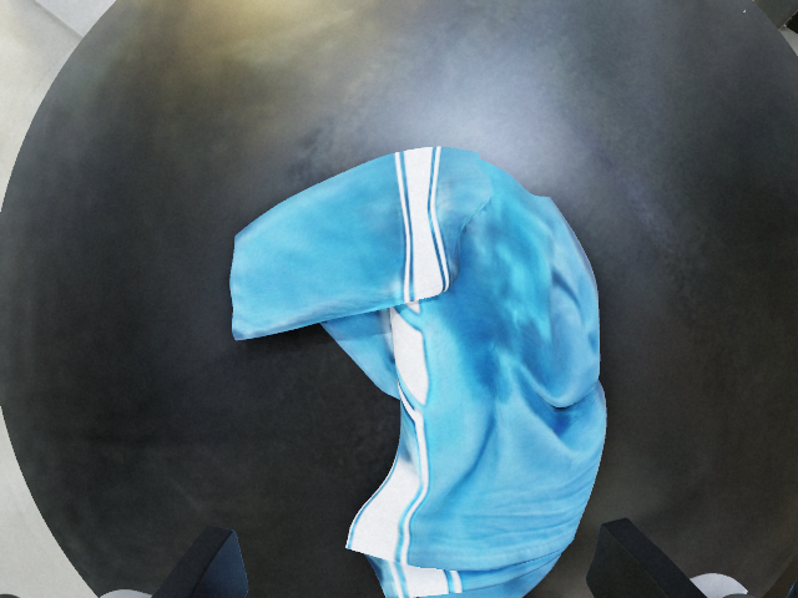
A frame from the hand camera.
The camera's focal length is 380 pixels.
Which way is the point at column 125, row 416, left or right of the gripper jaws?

Left

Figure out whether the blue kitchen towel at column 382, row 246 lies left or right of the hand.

Left

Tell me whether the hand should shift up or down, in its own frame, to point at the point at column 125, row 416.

Down

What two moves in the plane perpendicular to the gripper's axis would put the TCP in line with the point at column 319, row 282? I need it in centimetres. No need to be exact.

5cm to the left / 7cm up

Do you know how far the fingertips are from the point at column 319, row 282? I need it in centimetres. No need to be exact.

Around 16cm

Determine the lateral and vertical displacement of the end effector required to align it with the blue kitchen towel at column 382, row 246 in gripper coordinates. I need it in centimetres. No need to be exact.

2cm to the left / 9cm up

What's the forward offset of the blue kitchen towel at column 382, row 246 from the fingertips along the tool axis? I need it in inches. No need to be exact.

Around 5in

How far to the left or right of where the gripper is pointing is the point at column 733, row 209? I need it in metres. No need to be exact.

0.24m to the right

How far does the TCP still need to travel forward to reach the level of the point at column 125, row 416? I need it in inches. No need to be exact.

Around 6in

